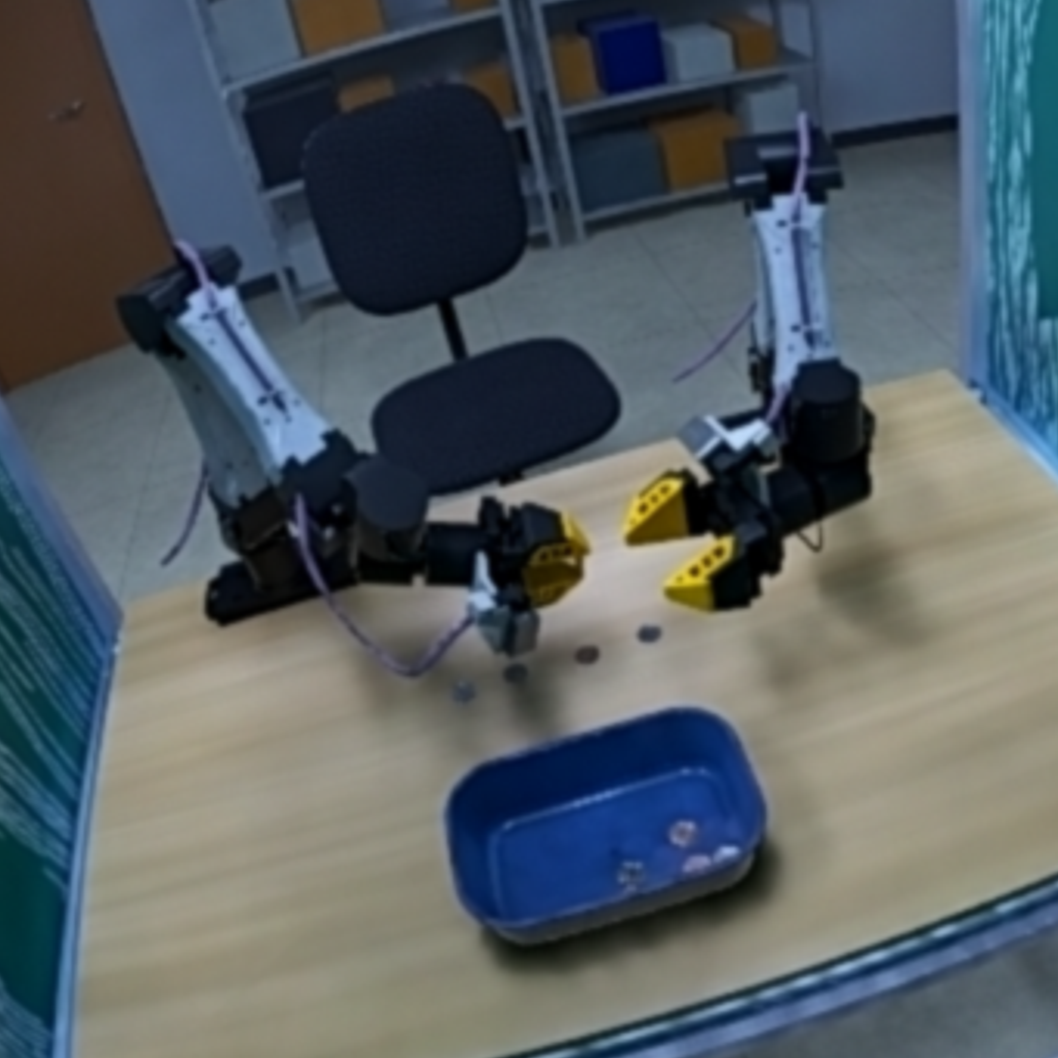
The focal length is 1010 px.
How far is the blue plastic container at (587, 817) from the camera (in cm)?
78.6
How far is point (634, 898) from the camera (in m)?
0.708
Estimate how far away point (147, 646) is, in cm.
109.3
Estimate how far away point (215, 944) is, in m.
0.785
